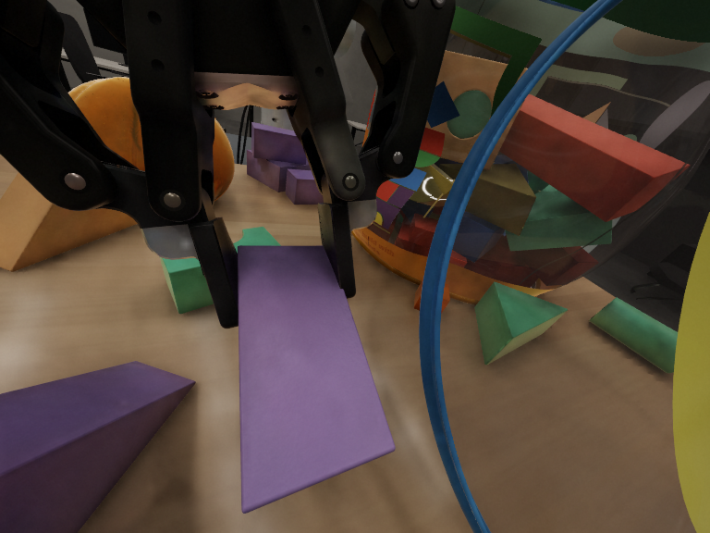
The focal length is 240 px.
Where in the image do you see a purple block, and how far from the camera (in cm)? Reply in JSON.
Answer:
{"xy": [310, 381], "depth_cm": 6.8}

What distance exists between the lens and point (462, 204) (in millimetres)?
73

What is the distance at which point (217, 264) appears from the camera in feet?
0.249

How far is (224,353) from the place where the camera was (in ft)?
0.495

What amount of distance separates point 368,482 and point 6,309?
0.224 metres

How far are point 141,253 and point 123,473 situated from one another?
0.161 m

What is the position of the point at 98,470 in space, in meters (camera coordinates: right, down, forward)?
(-0.092, 0.073, 0.087)

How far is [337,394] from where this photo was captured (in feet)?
0.222

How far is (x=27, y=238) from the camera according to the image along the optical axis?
162 millimetres

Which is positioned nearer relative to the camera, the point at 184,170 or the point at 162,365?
the point at 184,170

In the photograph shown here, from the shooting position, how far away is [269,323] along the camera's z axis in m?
0.075

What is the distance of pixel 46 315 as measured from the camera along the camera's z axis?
143mm

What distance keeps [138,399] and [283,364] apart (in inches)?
3.29

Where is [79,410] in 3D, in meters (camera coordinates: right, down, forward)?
(-0.098, 0.051, 0.086)

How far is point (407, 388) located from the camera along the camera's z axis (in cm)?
16.2

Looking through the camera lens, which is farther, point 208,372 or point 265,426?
point 208,372

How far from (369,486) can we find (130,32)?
6.99 inches

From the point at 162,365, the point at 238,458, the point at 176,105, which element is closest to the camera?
the point at 176,105
